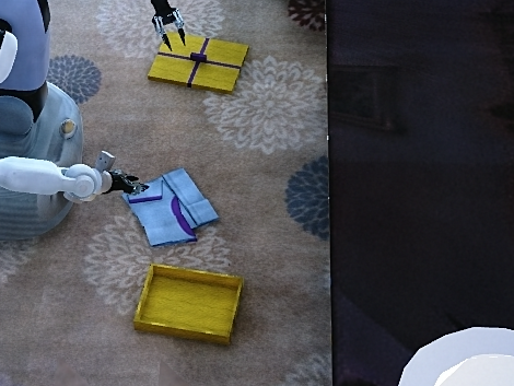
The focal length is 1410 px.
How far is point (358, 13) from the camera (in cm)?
430.1
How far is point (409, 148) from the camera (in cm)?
392.8
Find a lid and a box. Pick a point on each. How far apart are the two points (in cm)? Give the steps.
Lid: pixel (183, 62), depth ≈ 490.2 cm
Box: pixel (180, 308), depth ≈ 422.5 cm
Gap in the image plane ≈ 81.2 cm
Depth gap = 490.2 - 422.5 = 67.7 cm
Distance = sqrt(gap in the image plane^2 + depth gap^2) = sqrt(81.2^2 + 67.7^2) = 105.7 cm
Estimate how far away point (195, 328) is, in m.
4.17
